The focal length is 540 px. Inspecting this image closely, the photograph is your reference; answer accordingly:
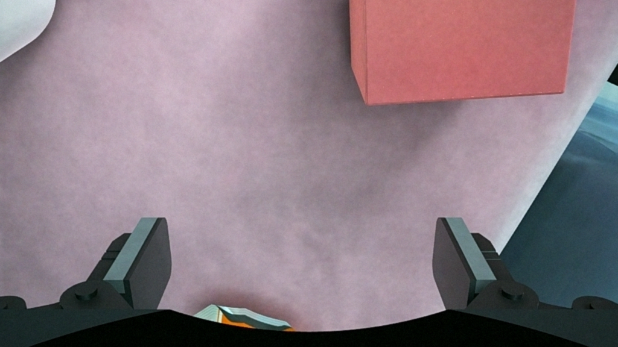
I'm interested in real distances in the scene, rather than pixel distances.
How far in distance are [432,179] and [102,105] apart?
6.64 inches

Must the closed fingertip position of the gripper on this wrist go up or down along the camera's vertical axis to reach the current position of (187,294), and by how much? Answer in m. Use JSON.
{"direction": "down", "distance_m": 0.049}

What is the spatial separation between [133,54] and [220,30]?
43 millimetres

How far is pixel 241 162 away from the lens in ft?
0.896

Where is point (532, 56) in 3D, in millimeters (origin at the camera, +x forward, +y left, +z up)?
(187, -78, 41)

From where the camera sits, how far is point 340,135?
0.878 ft

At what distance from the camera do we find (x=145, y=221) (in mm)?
163

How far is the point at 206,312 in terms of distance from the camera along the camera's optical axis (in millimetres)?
293

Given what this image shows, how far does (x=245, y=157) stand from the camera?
27.2 centimetres

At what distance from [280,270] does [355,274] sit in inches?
1.64

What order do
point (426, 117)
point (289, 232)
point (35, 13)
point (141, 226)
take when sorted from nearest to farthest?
point (141, 226) < point (35, 13) < point (426, 117) < point (289, 232)

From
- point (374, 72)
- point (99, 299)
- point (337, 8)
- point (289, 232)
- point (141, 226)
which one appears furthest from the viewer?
point (289, 232)

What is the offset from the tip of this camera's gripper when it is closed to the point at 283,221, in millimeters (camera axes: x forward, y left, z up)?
(108, 11, -6)

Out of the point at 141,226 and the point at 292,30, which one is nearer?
the point at 141,226

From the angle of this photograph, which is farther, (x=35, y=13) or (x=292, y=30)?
(x=292, y=30)

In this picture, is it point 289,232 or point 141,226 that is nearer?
point 141,226

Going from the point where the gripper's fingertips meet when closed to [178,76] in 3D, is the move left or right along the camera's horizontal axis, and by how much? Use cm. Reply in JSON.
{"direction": "left", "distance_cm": 6.0}

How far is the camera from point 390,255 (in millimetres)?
295

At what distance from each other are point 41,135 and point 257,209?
11.4cm

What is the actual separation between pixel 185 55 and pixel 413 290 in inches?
6.95

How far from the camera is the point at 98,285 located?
0.131m

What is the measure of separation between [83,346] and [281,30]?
0.791 feet

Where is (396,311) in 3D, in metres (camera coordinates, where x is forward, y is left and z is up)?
(0.310, -0.051, -0.079)

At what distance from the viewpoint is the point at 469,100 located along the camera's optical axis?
26.1 centimetres

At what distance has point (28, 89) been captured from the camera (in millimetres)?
258

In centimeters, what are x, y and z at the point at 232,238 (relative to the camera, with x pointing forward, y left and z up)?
(29.0, 4.2, -3.5)

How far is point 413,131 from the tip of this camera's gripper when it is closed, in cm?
11.2
